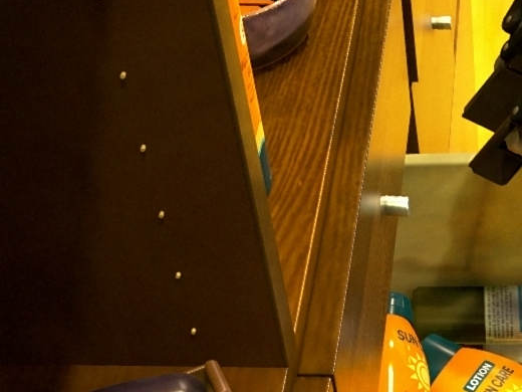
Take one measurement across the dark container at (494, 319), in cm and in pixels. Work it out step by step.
Physical span: about 4.3 cm
Edges: (494, 285), (494, 343)
Span in pixels = 343 - 285 = 58 px
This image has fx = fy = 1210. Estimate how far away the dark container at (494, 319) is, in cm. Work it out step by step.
Depth = focal length * physical span / span in pixels = 1210 * 4.3 / 58 = 89.7 cm
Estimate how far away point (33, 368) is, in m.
0.522
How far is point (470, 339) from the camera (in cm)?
88.3
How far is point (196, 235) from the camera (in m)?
0.461
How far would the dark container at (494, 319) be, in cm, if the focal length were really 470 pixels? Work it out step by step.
Depth = focal length * physical span / span in pixels = 470 * 4.3 / 58 = 34.8 cm
